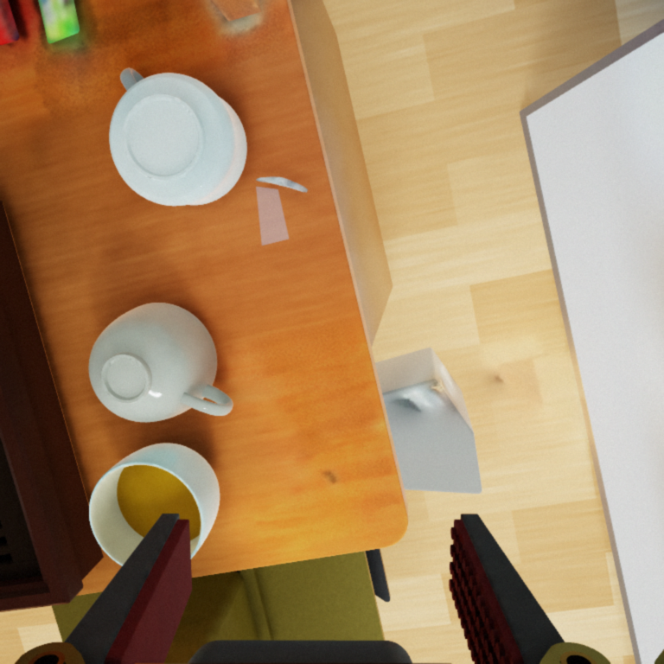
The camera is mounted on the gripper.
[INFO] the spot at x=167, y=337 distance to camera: 12 inches.
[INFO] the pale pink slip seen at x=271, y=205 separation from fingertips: 8 inches.
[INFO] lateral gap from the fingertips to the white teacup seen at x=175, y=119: Left 3 inches.
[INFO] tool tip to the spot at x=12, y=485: 9 inches.
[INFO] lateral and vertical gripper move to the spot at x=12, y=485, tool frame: The in-plane displacement from the gripper axis to the spot at x=12, y=485 amounts to 7 inches left and 2 inches down.
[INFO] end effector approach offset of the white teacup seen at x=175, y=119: 5 inches.
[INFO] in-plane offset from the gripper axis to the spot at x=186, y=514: To line the gripper up with the spot at x=186, y=514 in its own frame, it should move 3 inches left and 3 inches down.
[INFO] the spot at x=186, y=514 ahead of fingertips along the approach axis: 6 inches.
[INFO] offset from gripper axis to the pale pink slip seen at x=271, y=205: The gripper should go 1 inch left and 4 inches up.
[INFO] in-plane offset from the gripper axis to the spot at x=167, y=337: Left 3 inches, up 1 inch.
